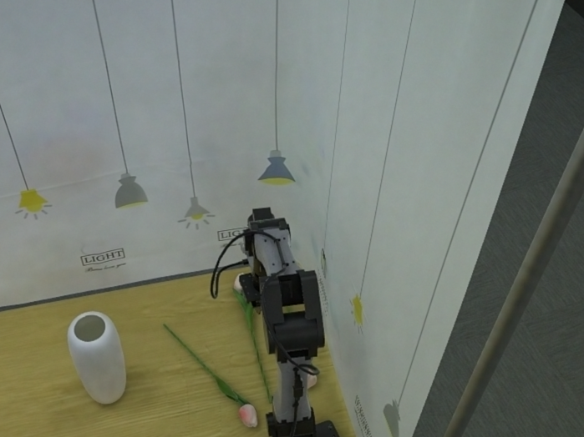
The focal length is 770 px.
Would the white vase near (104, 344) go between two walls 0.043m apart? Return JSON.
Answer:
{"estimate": false}
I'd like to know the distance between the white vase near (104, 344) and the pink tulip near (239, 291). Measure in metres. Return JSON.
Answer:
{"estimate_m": 0.42}
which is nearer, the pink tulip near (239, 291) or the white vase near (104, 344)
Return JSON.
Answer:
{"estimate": "white vase"}
